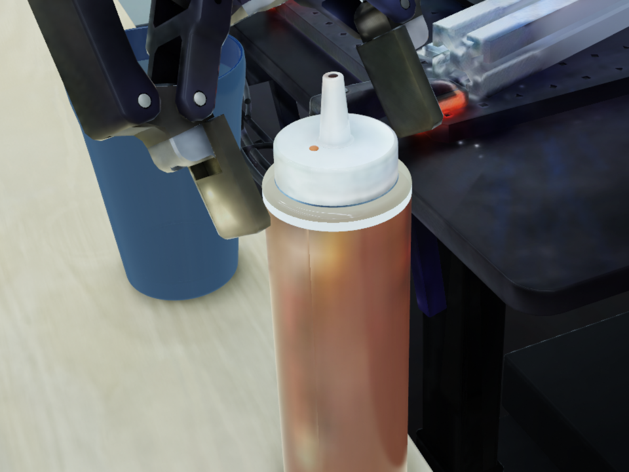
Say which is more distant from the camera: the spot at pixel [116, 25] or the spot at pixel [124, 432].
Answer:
The spot at pixel [124, 432].
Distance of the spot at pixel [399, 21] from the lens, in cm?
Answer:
Approximately 35.0cm.
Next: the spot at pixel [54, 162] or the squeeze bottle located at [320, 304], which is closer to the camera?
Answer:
The squeeze bottle located at [320, 304].
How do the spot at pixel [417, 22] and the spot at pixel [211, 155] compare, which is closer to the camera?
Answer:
The spot at pixel [211, 155].
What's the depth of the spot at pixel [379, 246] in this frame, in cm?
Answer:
Approximately 31.6cm.
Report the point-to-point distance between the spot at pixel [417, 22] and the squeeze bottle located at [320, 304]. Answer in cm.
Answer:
Approximately 10.9cm.
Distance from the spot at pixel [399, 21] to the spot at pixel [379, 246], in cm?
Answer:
Approximately 8.5cm.
